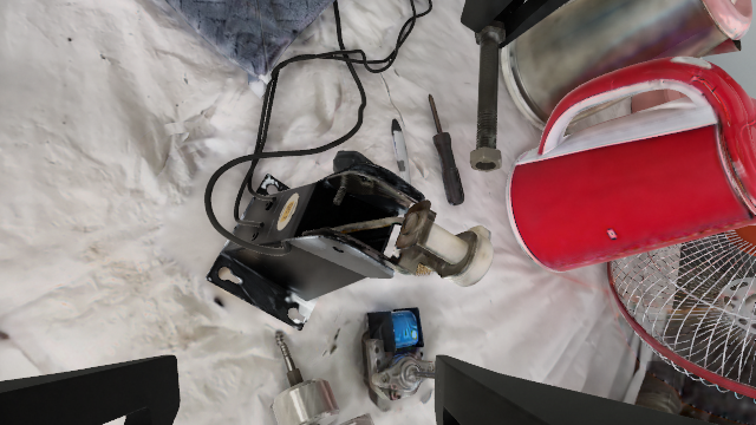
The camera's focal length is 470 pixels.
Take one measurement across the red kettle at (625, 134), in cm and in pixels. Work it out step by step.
Real size ≈ 19.5 cm
Edge pixels: (610, 72), (654, 250)
Size in the image = sqrt((654 - 610)^2 + (250 - 72)^2) = 183 px
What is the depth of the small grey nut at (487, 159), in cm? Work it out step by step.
Real size ≈ 1.2 cm
Edge pixels: (470, 159), (502, 159)
Size in the image = 502 - 470 = 32 px
Distance = focal length * real size / size in the image = 470 * 1.2 / 32 = 17.6 cm
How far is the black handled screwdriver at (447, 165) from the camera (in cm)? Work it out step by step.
Real size ≈ 13.3 cm
Edge pixels: (431, 94), (457, 205)
Size in the image = sqrt((457 - 431)^2 + (205 - 94)^2) = 114 px
Distance = focal length * real size / size in the image = 470 * 13.3 / 114 = 54.8 cm
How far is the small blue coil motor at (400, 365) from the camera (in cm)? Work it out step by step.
Real size ≈ 8.0 cm
Edge pixels: (393, 309), (405, 397)
Size in the image = sqrt((405 - 393)^2 + (397 - 309)^2) = 89 px
Distance = focal length * real size / size in the image = 470 * 8.0 / 89 = 42.2 cm
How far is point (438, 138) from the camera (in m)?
0.532
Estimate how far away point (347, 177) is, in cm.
29.8
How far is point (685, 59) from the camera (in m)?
0.435
